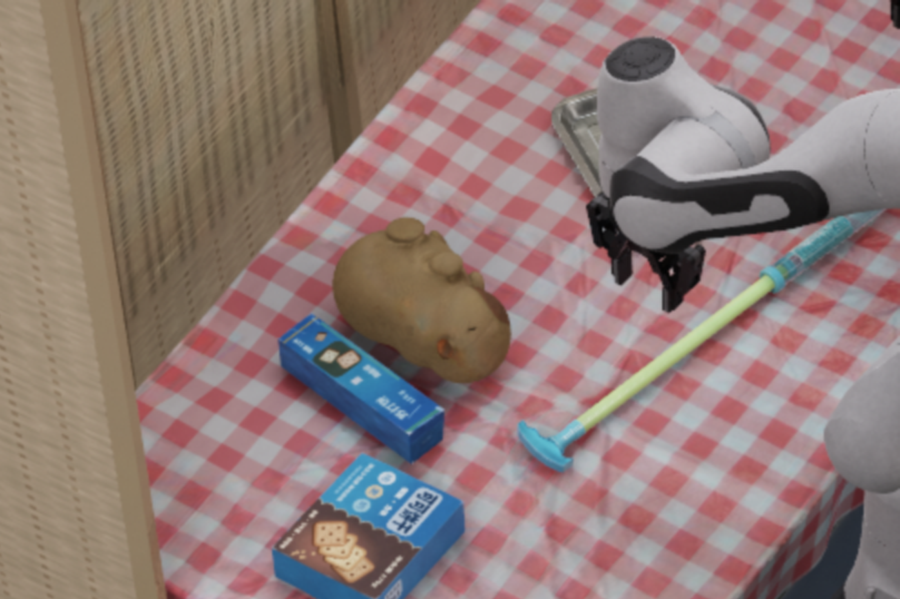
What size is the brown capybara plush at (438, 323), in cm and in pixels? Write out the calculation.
Real span ≈ 20.8 cm
Edges: (356, 241), (489, 374)
Span in pixels = sqrt((489 - 356)^2 + (374 - 241)^2) = 188 px
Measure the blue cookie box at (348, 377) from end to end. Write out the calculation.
Real span ≈ 21.5 cm
Edges: (286, 331), (437, 443)
Span in pixels = sqrt((437 - 286)^2 + (443 - 331)^2) = 188 px
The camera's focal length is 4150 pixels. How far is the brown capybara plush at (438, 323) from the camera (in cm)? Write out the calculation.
Distance from the camera = focal length * real span / span in pixels = 4150 * 20.8 / 188 = 459.1 cm
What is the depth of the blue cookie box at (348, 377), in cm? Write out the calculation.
Distance from the camera = focal length * real span / span in pixels = 4150 * 21.5 / 188 = 474.6 cm
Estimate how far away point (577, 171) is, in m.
4.75
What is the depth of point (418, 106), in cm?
484.3
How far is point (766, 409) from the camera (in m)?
4.50
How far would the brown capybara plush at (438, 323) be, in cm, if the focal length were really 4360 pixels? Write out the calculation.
Distance from the camera = focal length * real span / span in pixels = 4360 * 20.8 / 188 = 482.4 cm
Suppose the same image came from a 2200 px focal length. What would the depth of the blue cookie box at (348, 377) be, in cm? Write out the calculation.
Distance from the camera = focal length * real span / span in pixels = 2200 * 21.5 / 188 = 251.6 cm
